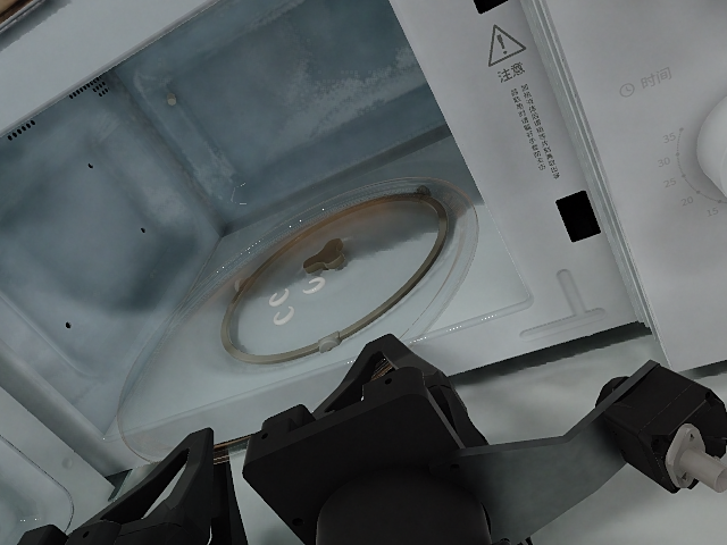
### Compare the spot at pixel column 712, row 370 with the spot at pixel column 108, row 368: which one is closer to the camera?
spot at pixel column 712, row 370

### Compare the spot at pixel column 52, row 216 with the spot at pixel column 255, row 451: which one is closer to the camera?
spot at pixel column 255, row 451

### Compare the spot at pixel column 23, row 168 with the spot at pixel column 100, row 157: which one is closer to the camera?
spot at pixel column 23, row 168

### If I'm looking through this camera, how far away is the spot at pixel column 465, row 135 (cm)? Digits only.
24.0

